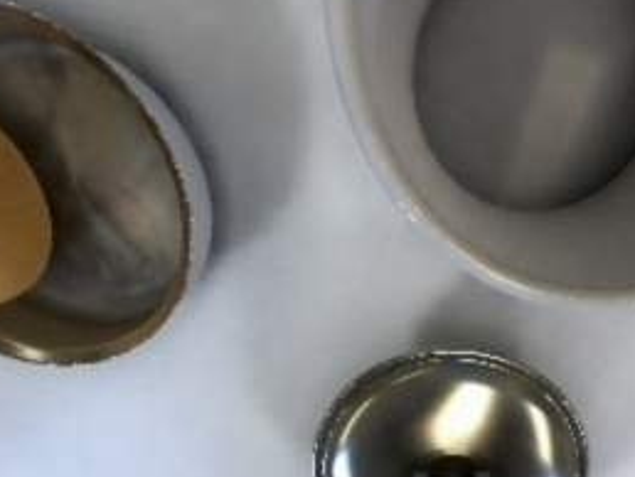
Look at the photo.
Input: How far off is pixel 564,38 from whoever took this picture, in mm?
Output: 147 mm
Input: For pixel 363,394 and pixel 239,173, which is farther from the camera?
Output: pixel 239,173
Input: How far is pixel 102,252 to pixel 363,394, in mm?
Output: 103 mm
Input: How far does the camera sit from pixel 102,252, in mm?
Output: 202 mm
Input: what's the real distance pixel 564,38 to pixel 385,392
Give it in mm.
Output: 115 mm
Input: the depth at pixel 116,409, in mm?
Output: 215 mm
